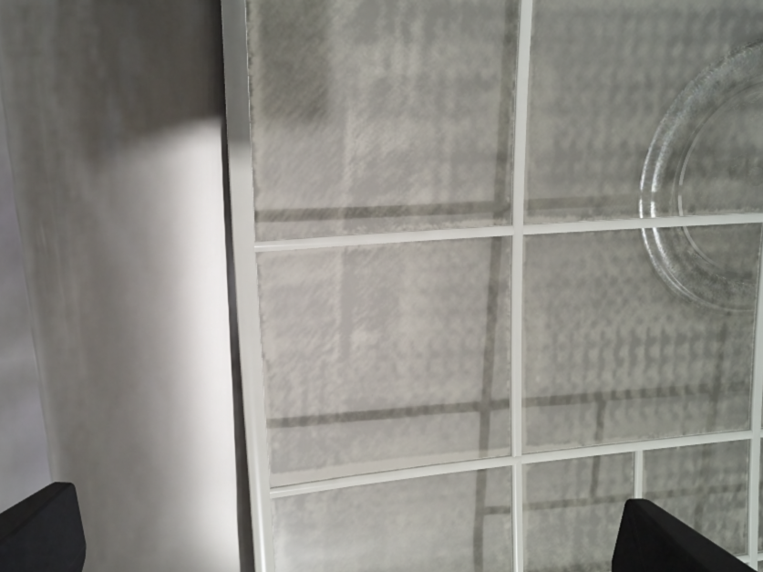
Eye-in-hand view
What tool-frame translation puts the tip on point (x=519, y=559)? Answer: Right by 6.3 cm, down by 13.5 cm, forward by 12.6 cm
10 cm forward along the gripper axis — would that still leave it short of point (x=730, y=221)? Reply YES or NO. Answer: YES
Need the left-right offset of point (x=730, y=221) wrt the fingertips. Answer: Right by 13.9 cm
